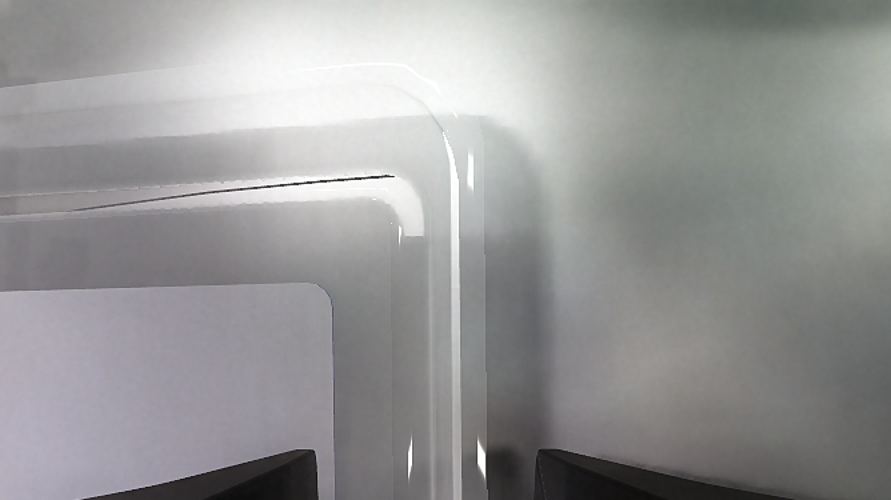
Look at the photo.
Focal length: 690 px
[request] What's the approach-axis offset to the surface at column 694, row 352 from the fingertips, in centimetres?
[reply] 1.0 cm
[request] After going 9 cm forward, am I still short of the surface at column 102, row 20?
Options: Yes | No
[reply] No
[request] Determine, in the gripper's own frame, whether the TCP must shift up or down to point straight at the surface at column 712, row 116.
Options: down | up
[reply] up
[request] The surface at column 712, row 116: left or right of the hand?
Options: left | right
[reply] right
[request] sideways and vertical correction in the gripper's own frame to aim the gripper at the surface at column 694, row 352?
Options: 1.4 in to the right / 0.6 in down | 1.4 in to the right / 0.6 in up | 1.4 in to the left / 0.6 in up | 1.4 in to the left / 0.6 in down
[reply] 1.4 in to the right / 0.6 in up
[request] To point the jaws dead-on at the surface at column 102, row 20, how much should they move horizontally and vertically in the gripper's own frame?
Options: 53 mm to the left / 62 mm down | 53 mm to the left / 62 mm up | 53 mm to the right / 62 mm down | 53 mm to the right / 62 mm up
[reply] 53 mm to the left / 62 mm up
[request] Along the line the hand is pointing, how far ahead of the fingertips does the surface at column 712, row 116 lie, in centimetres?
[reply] 1.7 cm
